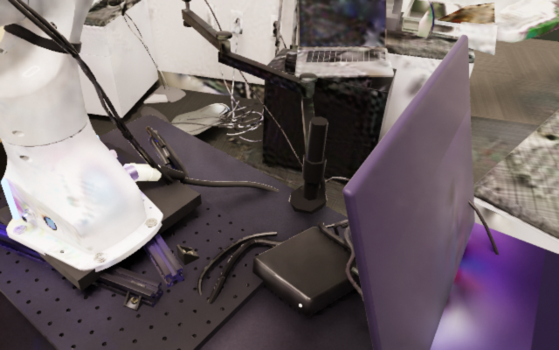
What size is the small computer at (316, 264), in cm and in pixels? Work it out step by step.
Real span ≈ 12.0 cm
Endpoints: (273, 292), (344, 248)
Span in pixels = sqrt((344 - 273)^2 + (292 - 248)^2) = 84 px
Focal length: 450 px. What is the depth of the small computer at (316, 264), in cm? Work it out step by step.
Depth = focal length * real span / span in pixels = 450 * 12.0 / 84 = 64.3 cm
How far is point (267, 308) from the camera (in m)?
0.61
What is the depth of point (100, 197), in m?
0.59
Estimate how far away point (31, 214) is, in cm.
60.4
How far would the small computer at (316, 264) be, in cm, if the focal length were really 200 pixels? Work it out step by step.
Depth = focal length * real span / span in pixels = 200 * 12.0 / 84 = 28.6 cm
